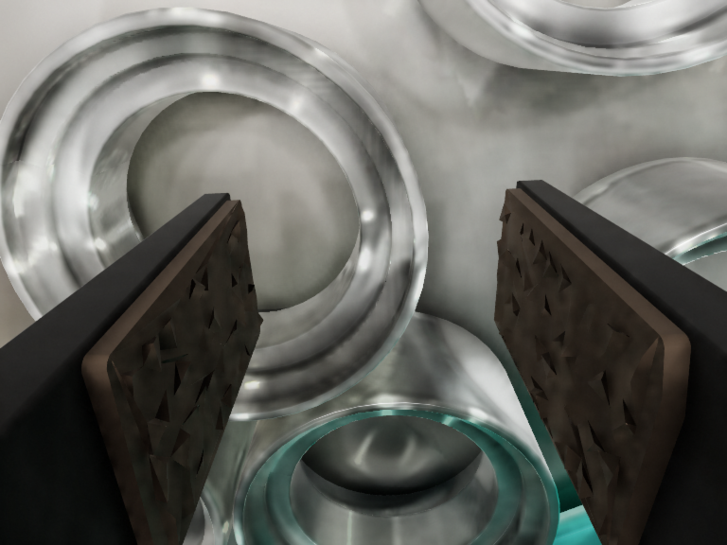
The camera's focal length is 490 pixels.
Is the camera closer to the spot at (122, 114) than to the spot at (199, 273)? Answer in JSON.
=> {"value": false}
How far back from the lens is the spot at (233, 368) in centimetres? Answer in JSON.
=> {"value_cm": 6.9}
i need the depth for the spot at (36, 304)
[centimetres] Answer in JSON.
=> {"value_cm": 8.8}
Say whether the spot at (112, 59) is located less than 10 centimeters from the camera that shot this. Answer in JSON.
=> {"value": true}
i need the depth for the spot at (534, 265)
[centimetres] Answer in JSON.
=> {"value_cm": 6.3}
In this picture, how far from the camera is the spot at (162, 86) in centimetres? Answer in JSON.
=> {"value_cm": 8.1}
